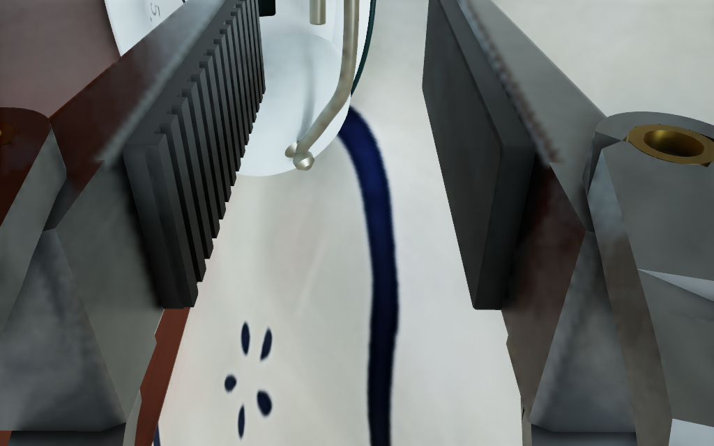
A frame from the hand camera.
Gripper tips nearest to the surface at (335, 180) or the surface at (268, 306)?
The surface at (335, 180)
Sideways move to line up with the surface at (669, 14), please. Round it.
Right 8 cm
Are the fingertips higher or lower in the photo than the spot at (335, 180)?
Higher
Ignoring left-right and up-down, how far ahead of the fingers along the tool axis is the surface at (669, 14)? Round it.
3 cm
